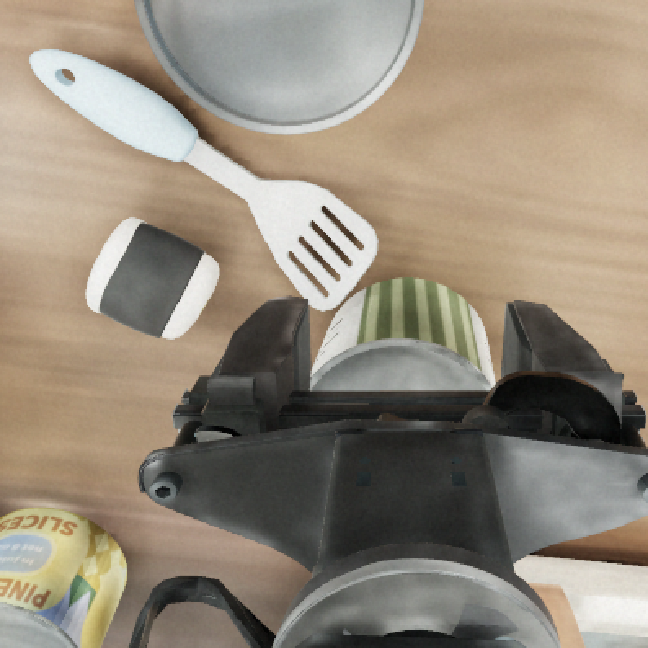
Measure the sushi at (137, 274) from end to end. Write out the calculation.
True size: about 3.6 cm
Edges: (99, 256), (205, 306)
Apparent size = sqrt((205 - 99)^2 + (306 - 256)^2) = 117 px
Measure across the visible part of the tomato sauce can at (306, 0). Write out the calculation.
True size: about 6.3 cm
Edges: (134, 0), (424, 0)
Apparent size = 424 - 134 = 290 px
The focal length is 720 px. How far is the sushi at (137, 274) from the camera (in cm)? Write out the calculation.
Depth = focal length * true size / apparent size = 720 * 3.6 / 117 = 22.2 cm
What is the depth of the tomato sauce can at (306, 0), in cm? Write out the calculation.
Depth = focal length * true size / apparent size = 720 * 6.3 / 290 = 15.6 cm
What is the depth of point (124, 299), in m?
0.226
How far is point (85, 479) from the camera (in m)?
0.293
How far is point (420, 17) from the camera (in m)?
0.158
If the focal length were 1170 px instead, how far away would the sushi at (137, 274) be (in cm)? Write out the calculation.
Depth = focal length * true size / apparent size = 1170 * 3.6 / 117 = 36.0 cm
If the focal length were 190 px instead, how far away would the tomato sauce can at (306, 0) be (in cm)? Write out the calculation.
Depth = focal length * true size / apparent size = 190 * 6.3 / 290 = 4.1 cm
